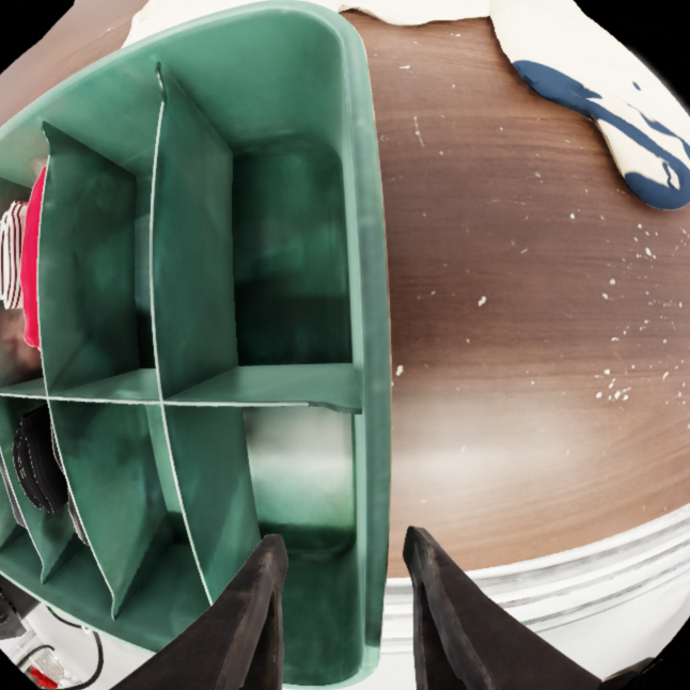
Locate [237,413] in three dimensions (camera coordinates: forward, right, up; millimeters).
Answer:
(148, -49, -32)

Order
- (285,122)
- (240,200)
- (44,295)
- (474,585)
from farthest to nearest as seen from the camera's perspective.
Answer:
(240,200)
(285,122)
(44,295)
(474,585)

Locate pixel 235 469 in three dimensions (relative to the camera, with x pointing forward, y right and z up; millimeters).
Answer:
(140, -49, -56)

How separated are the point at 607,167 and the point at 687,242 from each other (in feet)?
0.268

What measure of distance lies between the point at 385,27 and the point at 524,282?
6.50 inches

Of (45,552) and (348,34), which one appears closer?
(348,34)

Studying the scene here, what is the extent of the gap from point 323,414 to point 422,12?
23.4 cm

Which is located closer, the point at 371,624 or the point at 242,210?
the point at 371,624

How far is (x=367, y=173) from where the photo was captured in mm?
64

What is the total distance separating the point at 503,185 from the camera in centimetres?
14.1

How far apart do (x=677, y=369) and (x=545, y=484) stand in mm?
121

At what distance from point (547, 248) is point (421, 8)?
0.524 feet

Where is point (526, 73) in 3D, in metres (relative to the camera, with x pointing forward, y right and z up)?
(0.122, 0.099, 0.146)

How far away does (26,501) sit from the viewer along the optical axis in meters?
0.107

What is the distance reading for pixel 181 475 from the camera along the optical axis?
0.094m

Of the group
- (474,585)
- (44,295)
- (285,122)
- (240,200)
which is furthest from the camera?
(240,200)

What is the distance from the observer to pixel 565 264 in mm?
142

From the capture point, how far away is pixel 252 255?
0.486ft

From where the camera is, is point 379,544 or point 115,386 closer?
point 379,544

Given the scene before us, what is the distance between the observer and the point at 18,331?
0.387 feet

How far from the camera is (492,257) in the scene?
0.145 meters

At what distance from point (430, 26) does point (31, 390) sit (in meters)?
0.282

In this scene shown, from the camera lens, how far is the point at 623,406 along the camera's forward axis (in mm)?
147
